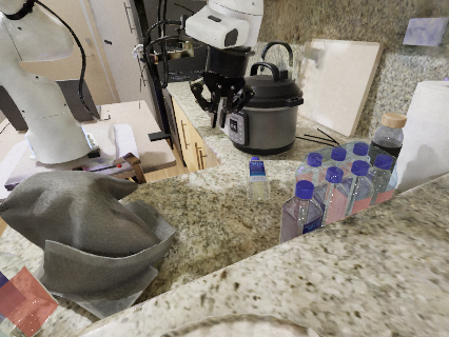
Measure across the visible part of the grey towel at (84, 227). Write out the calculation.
Physical span ~ 26.1 cm
Opposite edges: (38, 172), (140, 294)
Span in pixels = sqrt((140 - 38)**2 + (294 - 172)**2) = 159 px
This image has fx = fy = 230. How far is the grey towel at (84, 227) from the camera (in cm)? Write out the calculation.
Distance = focal length * physical span / span in pixels = 230 * 26.1 / 159 = 37.8 cm
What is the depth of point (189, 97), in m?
1.54
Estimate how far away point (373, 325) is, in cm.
25.6
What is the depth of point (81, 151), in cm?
74.3
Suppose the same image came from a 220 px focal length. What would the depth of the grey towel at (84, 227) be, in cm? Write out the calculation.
Distance = focal length * physical span / span in pixels = 220 * 26.1 / 159 = 36.1 cm
